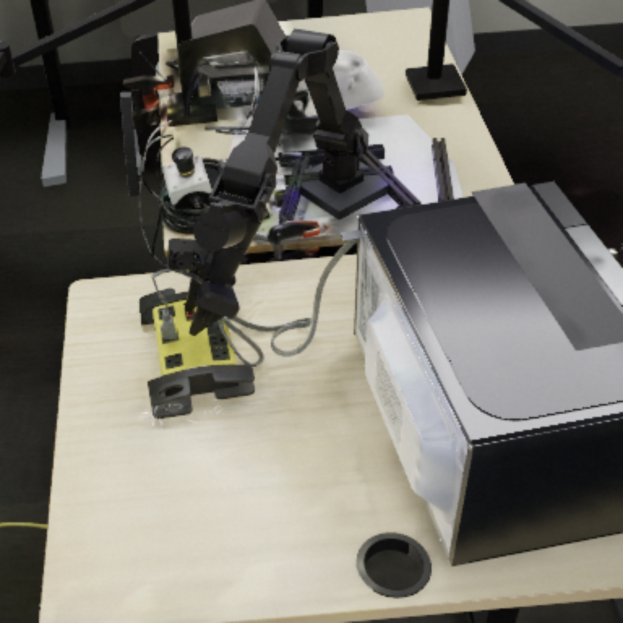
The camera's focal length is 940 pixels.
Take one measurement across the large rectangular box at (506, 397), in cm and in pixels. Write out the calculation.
Physical span ≈ 48.9 cm
Endpoints: (467, 196), (536, 549)
Span in the image = sqrt((536 - 467)^2 + (549 - 196)^2) = 360 px
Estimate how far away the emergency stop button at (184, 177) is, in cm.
184.9
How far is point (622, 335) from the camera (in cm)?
112.7
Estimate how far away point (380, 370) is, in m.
1.246
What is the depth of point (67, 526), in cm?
129.7
